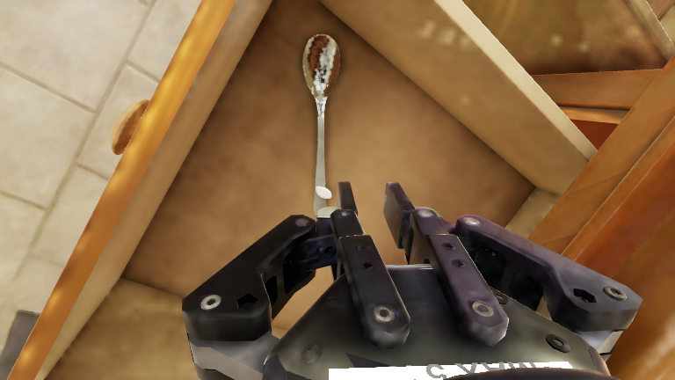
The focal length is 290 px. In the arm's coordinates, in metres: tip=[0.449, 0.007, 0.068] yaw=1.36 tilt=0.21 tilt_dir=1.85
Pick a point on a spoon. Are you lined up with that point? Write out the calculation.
Spoon: pixel (325, 59)
Going straight down, the gripper lands at: (324, 153)
Error right in the picture ≈ 0.001 m
Error up in the picture ≈ 0.085 m
Picture right, in the arm's axes = (cos(yaw), sin(yaw)) = (cos(1.36), sin(1.36)) = (0.209, 0.978)
Picture up, in the arm's axes = (-sin(yaw), cos(yaw)) = (-0.978, 0.209)
Move = error right × picture right + error up × picture up = 0.001 × (0.209, 0.978) + 0.085 × (-0.978, 0.209) = (-0.083, 0.019) m
Target = tip + move = (0.449, 0.007) + (-0.083, 0.019) = (0.366, 0.026) m
Distance to move = √((-0.083)² + 0.019²) = 0.085 m
Lined up (within 0.02 m)? 0.085 ≥ 0.02, so no
